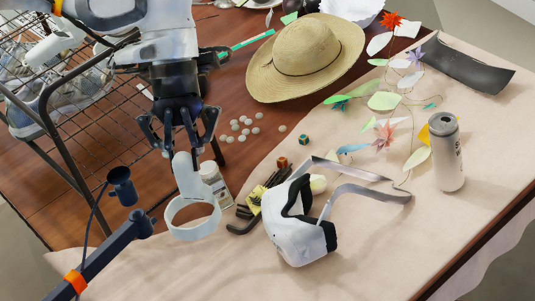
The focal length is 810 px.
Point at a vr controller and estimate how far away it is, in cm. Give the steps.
Location: (189, 184)
Opposite edges: (173, 170), (202, 236)
Span in pixels = sqrt((202 - 173)**2 + (236 - 170)**2) = 72 px
True span ~ 11.8 cm
Distance from the camera = focal length * true span / span in pixels = 810 * 11.8 / 72 = 132.8 cm
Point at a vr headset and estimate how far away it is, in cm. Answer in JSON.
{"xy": [286, 233], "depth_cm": 149.3}
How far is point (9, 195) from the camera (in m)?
1.86
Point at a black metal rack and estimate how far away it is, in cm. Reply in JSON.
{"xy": [46, 122], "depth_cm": 144.9}
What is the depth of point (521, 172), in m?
1.62
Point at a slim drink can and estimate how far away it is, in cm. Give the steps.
Location: (448, 178)
Opposite edges: (431, 153), (461, 150)
Span in pixels = sqrt((461 - 431)**2 + (153 - 150)**2) = 30 px
True span ~ 5.6 cm
Distance from the camera = focal length * true span / span in pixels = 810 * 5.6 / 30 = 151.2 cm
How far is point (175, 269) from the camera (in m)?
1.58
